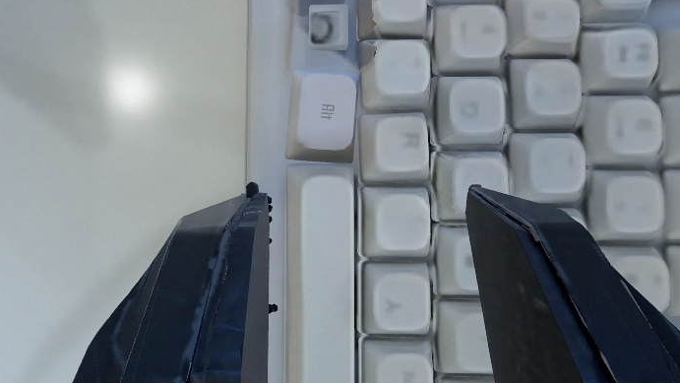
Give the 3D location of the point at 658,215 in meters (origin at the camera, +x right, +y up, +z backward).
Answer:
(0.077, -0.005, -0.147)

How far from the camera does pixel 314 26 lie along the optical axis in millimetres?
151

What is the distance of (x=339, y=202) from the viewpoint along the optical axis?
0.471ft

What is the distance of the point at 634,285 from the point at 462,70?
6.6 cm

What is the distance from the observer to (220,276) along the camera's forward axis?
0.07m

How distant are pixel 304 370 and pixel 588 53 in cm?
10.6

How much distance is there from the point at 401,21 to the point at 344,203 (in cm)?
4.8

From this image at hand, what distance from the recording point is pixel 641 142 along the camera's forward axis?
148 millimetres

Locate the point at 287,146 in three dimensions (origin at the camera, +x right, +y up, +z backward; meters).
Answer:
(-0.013, 0.012, -0.148)

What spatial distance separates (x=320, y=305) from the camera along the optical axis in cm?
14.3

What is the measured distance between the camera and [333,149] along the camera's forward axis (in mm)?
143

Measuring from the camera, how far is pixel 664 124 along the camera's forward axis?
0.15 m

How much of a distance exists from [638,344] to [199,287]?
4.5 centimetres

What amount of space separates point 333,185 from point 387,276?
0.083ft

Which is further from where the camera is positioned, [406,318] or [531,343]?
[406,318]

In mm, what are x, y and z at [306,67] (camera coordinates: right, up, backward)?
(-9, 33, -155)

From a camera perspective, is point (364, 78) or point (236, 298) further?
point (364, 78)

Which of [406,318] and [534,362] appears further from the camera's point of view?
[406,318]

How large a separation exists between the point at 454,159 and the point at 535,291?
0.263ft

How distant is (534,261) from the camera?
70 mm

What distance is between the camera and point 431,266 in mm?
154
